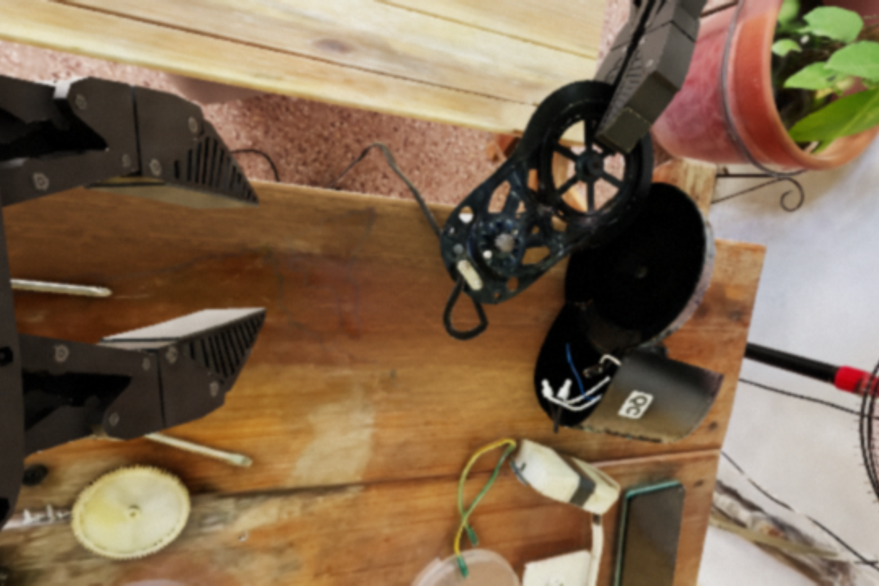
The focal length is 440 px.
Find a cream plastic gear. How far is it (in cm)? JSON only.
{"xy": [114, 524], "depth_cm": 29.9}
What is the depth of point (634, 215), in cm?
32.9
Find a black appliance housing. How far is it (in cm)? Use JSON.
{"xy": [643, 399], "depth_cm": 33.3}
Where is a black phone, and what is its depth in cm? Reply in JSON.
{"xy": [640, 562], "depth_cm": 48.1}
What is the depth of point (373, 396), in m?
0.358
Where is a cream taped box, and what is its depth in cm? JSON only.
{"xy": [591, 484], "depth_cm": 38.4}
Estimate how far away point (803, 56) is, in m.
1.025
